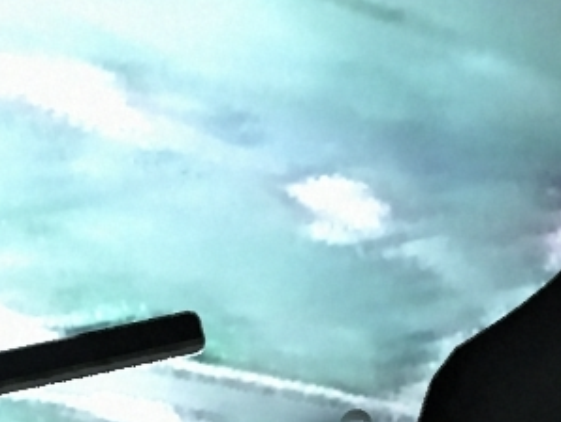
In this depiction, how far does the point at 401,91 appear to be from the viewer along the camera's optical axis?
0.238 meters

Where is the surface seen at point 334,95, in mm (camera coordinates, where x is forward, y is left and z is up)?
(239, -13, 27)

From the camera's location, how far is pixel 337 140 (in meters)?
0.239

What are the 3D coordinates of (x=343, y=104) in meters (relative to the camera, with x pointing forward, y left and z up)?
(0.239, -0.015, 0.025)

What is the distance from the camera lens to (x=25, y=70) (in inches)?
9.58

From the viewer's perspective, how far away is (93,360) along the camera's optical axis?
268mm

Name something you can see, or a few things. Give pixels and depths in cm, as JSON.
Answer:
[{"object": "pale green board", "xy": [390, 174], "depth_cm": 23.9}]

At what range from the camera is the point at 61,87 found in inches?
9.57

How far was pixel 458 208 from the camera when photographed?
239 millimetres

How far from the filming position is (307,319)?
24.3 cm

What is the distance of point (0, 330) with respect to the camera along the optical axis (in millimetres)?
248

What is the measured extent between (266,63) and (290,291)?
0.175 feet

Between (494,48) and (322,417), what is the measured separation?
0.313 ft

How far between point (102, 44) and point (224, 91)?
3.0 cm
